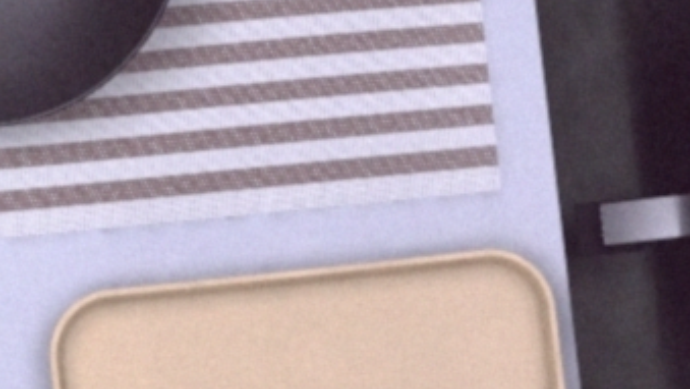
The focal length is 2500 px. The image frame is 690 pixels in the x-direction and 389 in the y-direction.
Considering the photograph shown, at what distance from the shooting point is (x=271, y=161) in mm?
1316

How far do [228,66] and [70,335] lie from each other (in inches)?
6.49

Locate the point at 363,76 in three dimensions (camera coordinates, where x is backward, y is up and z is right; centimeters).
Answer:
(-132.8, 6.3, 1.0)

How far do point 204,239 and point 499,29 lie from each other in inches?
7.71

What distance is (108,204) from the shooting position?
130.2 centimetres

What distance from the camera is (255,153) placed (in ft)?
4.315

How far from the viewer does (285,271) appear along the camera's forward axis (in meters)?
1.293

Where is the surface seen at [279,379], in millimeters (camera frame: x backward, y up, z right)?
(-1298, -96, -34)

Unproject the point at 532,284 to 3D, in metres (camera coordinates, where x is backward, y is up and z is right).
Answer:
(-1.316, -0.047, 0.099)

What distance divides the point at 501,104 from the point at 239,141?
0.143m

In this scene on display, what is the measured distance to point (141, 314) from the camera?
129.4 centimetres

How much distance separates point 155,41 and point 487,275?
21.4 centimetres

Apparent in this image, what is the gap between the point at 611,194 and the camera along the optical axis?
2070 millimetres

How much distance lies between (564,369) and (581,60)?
2.600 ft

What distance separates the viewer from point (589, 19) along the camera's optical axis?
208.9 centimetres

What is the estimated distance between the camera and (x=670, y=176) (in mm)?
2078

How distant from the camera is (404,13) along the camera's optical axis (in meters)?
1.336
